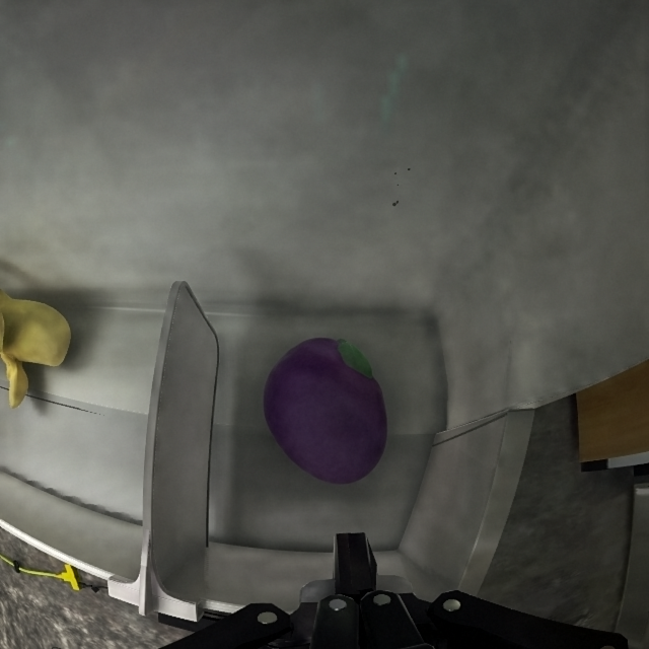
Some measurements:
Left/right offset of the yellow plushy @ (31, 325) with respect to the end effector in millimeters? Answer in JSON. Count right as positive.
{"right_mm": -219}
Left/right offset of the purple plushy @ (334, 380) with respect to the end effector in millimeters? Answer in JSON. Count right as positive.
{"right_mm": -6}
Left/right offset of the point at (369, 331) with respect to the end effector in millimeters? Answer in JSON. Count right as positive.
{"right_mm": 21}
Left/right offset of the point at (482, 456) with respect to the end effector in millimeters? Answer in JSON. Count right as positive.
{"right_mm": 61}
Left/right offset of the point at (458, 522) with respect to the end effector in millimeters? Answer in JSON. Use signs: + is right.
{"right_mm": 51}
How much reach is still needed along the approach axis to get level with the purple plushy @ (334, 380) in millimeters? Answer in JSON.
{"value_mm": 35}
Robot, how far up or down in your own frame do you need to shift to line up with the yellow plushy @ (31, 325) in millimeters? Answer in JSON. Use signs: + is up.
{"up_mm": 94}
